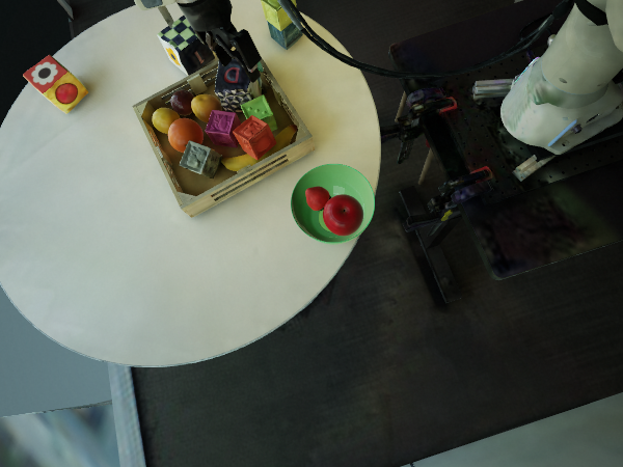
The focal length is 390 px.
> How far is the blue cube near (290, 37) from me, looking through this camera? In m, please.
Approx. 0.899 metres.
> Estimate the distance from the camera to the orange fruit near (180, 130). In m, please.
Approx. 0.794 metres.
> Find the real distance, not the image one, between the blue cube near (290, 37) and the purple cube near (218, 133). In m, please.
Approx. 0.301 metres.
